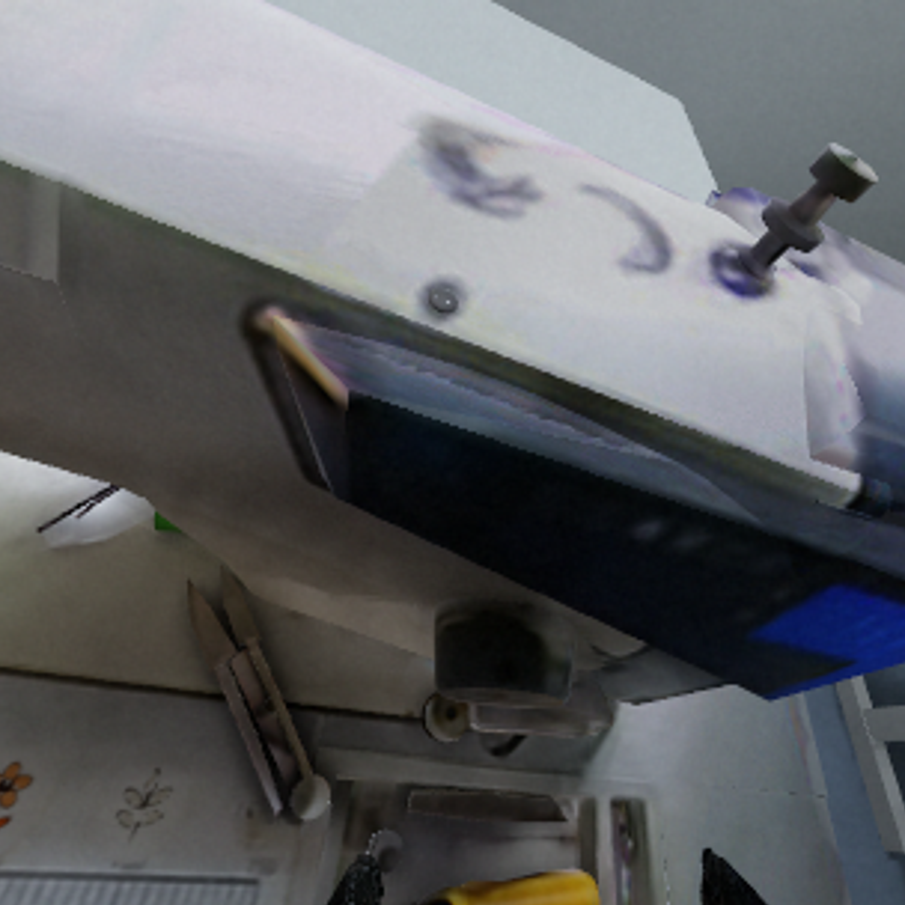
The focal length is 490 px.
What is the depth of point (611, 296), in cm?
10.6
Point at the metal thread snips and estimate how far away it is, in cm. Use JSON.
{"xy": [263, 704], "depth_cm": 22.9}
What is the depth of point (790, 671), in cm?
17.0
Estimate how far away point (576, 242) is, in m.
0.107
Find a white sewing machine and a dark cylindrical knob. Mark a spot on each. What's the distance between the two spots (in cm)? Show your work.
White sewing machine: pixel (7, 269), depth ≈ 7.8 cm
Dark cylindrical knob: pixel (525, 662), depth ≈ 15.9 cm
Gap in the image plane ≈ 13.0 cm
Depth gap = 15.9 − 7.8 = 8.1 cm
Total distance = √(gap in the image plane² + depth gap²) = √(13.0² + 8.1²) = 15.3 cm
